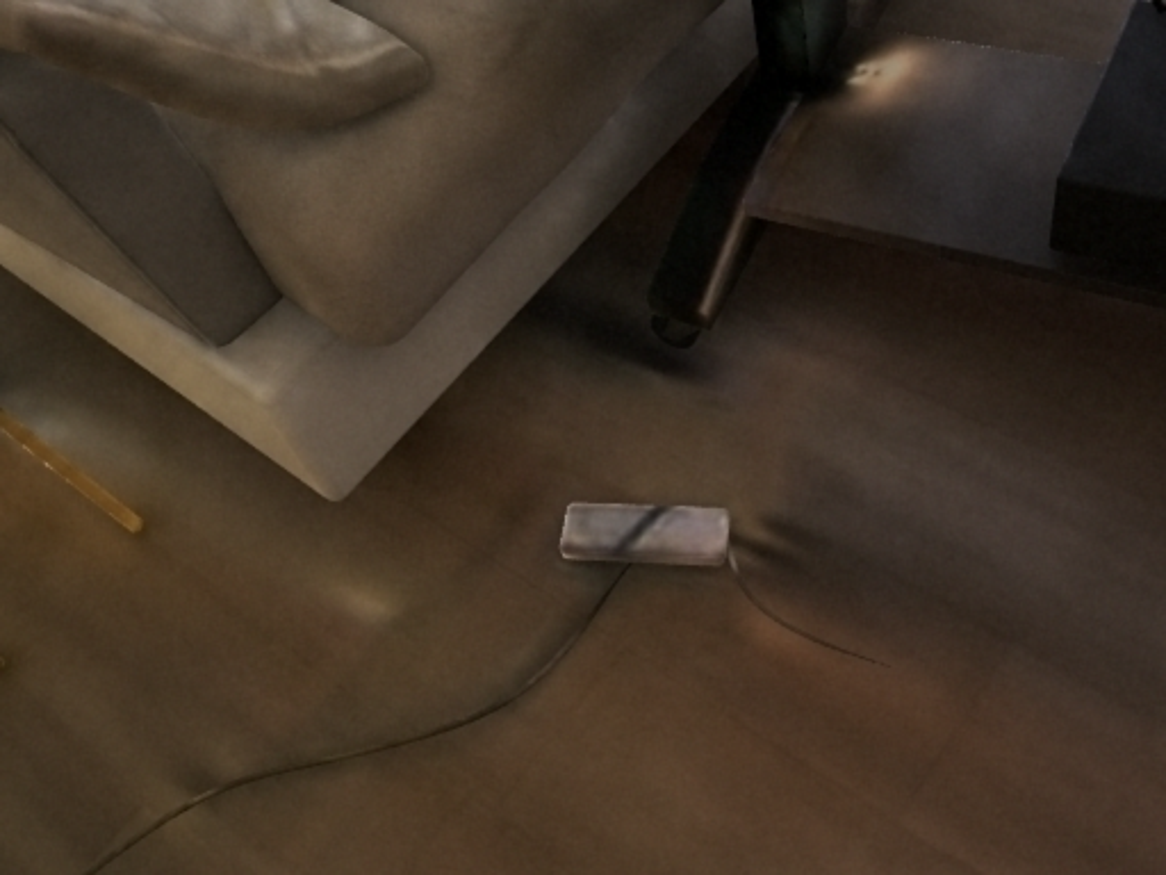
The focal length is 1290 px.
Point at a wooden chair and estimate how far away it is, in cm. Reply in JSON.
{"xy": [105, 504], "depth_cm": 136.3}
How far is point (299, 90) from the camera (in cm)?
101.1
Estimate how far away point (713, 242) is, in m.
1.288
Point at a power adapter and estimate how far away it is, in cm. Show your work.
Location: (602, 520)
Endpoints: (562, 531), (728, 537)
Size in the image = √((728 - 562)² + (537 - 531)²) = 166 px
Actual size ≈ 16.0 cm
Distance from the camera = focal length × actual size / size in the image = 1290 × 16.0 / 166 = 124.3 cm
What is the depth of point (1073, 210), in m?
1.106
